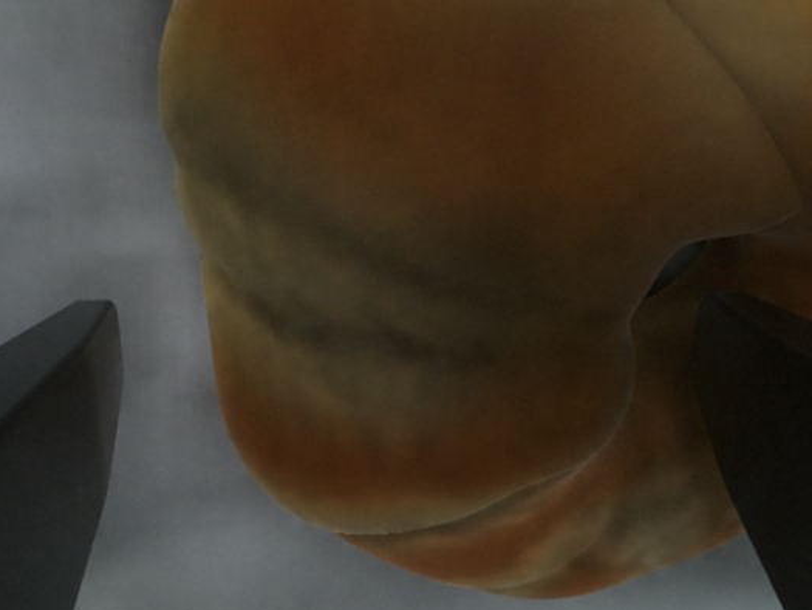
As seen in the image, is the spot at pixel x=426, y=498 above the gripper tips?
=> No
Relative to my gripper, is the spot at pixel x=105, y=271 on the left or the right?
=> Left
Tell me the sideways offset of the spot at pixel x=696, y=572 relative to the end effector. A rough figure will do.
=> 2 inches right
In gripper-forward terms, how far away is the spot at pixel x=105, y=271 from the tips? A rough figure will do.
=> Roughly 1 inch
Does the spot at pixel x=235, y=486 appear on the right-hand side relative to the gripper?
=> No
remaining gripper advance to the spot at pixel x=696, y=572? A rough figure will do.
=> Roughly 1 inch
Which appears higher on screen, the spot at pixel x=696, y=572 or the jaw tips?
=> The jaw tips
